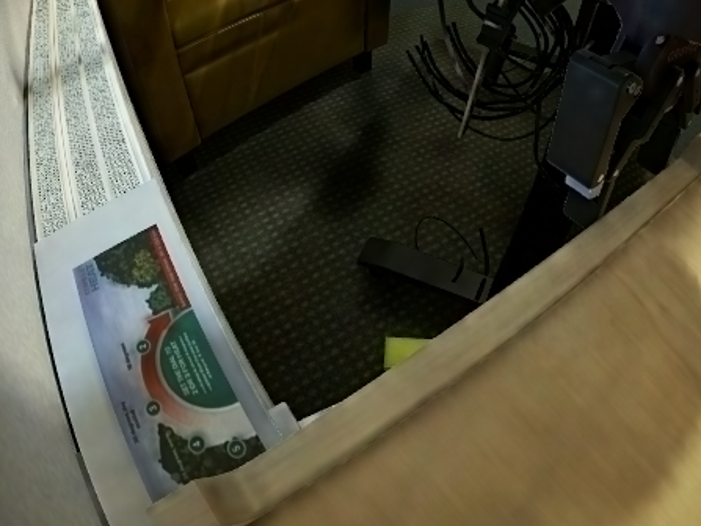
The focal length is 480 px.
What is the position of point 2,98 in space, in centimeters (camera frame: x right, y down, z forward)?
(-37.0, -17.0, 39.2)

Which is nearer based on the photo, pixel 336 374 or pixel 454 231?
pixel 336 374

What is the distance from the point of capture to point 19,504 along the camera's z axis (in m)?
0.164

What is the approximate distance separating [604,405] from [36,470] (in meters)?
0.277

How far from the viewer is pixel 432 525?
15.4cm

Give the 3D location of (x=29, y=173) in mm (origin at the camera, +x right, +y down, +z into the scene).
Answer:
(-324, -89, 401)

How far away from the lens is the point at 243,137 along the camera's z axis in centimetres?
131.8

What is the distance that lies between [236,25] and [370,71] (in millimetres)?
596

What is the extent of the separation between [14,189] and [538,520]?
45.8cm

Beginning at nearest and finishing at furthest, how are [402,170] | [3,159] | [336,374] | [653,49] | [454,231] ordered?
[653,49] → [3,159] → [336,374] → [454,231] → [402,170]

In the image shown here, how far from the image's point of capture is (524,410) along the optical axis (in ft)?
0.580

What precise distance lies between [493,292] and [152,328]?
0.708 m

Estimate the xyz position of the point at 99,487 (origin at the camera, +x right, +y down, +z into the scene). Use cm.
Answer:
(-15.6, 13.2, 24.2)

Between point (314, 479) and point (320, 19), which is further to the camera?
point (320, 19)

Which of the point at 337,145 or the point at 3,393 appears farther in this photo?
the point at 337,145

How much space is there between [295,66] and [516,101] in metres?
0.867

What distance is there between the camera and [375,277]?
3.418 feet

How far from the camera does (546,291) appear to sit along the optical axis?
204mm

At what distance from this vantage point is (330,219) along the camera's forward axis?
3.738 feet

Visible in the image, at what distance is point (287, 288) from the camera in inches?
40.75

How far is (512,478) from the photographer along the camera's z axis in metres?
0.162

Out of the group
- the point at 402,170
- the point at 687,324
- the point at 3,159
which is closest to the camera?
the point at 687,324

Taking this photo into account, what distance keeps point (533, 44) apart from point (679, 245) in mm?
1712
